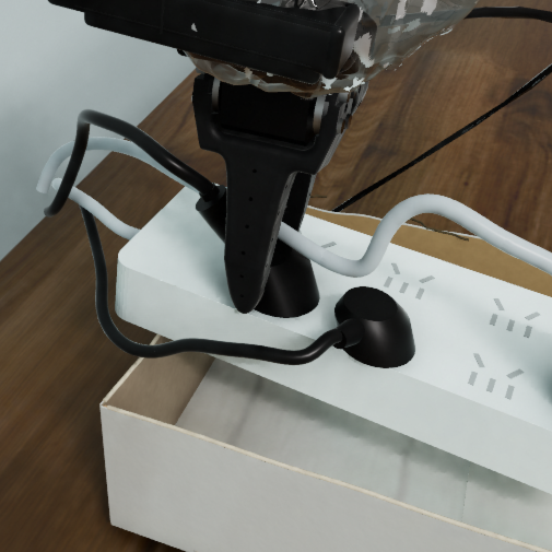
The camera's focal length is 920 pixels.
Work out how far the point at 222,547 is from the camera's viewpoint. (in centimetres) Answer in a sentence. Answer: That's 34.2 centimeters.
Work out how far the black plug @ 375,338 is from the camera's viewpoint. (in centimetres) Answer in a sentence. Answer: That's 31.9 centimeters.
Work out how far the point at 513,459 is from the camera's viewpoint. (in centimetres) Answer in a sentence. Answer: That's 32.4 centimeters.
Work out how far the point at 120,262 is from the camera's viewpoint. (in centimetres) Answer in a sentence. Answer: That's 34.8 centimeters.
